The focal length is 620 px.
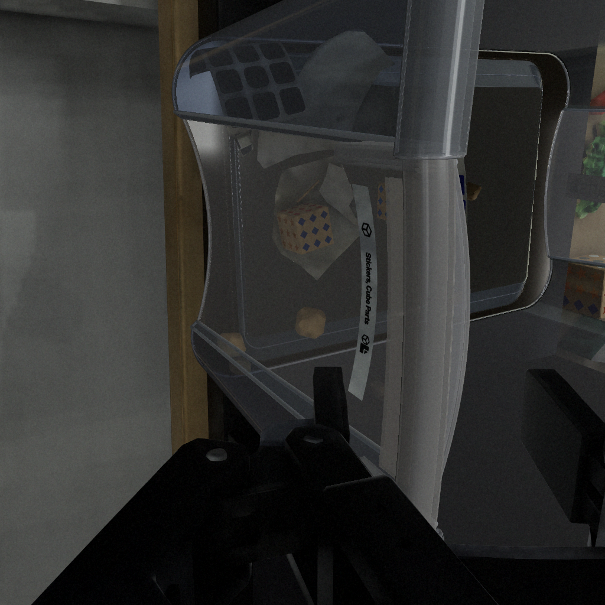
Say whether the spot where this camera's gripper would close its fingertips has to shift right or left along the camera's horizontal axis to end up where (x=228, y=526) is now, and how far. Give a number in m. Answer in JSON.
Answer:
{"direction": "left", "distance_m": 0.049}

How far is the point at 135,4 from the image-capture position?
1.575 ft

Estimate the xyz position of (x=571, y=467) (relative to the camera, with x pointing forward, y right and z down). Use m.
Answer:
(0.133, 0.058, 0.036)

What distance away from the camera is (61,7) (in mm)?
495

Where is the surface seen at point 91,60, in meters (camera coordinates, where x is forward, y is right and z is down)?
(0.556, -0.190, -0.219)

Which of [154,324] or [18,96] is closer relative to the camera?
[18,96]

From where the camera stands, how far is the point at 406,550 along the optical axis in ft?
0.269

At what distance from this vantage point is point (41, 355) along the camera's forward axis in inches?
23.48

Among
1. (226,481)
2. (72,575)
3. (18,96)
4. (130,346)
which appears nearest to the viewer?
(72,575)

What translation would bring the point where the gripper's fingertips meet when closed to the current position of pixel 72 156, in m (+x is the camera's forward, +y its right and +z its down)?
(0.399, -0.247, -0.160)

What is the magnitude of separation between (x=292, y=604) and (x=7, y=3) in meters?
0.518

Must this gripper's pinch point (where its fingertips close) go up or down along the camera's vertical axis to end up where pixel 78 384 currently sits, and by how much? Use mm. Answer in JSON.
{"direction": "down", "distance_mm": 57}

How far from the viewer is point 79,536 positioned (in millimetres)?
663

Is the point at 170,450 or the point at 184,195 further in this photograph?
the point at 170,450

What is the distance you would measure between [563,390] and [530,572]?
6.8cm

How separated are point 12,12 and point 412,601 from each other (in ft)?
1.913

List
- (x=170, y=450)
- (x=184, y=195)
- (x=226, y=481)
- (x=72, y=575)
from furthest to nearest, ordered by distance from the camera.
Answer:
(x=170, y=450), (x=184, y=195), (x=226, y=481), (x=72, y=575)

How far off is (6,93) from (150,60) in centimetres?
13.2

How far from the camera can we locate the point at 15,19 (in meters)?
0.519

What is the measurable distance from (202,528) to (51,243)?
1.693 ft

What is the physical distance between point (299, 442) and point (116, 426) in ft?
1.904

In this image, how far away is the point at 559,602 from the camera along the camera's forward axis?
83 millimetres

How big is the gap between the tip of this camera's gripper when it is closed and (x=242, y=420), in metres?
0.346

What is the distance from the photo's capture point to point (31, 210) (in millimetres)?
561

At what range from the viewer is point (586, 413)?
0.447 ft

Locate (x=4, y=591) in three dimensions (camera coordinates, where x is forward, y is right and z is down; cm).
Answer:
(63.5, -30.8, 29.9)

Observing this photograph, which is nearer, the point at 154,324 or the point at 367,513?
the point at 367,513
